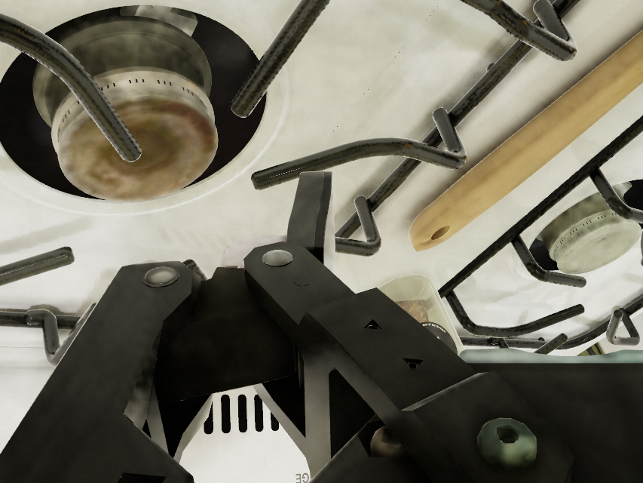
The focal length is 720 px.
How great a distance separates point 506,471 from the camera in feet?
0.23

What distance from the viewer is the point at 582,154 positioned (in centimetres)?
35.6

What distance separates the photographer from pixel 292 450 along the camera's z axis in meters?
0.41

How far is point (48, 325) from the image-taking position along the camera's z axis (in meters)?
0.32

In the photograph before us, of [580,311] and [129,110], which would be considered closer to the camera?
[129,110]

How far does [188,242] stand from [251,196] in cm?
4.2

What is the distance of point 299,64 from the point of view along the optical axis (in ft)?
0.93

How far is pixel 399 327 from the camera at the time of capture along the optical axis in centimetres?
9.4

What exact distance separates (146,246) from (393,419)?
282 mm

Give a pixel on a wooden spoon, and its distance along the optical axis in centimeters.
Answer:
[540,151], 31.6 centimeters

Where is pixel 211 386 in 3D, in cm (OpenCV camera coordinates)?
(-1.8, 2.4, 11.8)

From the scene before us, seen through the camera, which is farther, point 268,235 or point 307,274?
point 268,235

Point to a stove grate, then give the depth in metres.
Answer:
[555,38], 0.240 metres

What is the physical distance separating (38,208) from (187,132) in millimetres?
81

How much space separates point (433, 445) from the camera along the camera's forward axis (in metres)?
0.08

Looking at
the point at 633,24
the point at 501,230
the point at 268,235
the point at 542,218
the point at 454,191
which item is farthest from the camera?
the point at 542,218

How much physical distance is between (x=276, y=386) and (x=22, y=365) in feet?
0.82

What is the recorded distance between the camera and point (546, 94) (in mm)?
307

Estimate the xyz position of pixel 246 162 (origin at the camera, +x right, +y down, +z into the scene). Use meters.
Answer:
(-0.033, -0.035, 0.317)
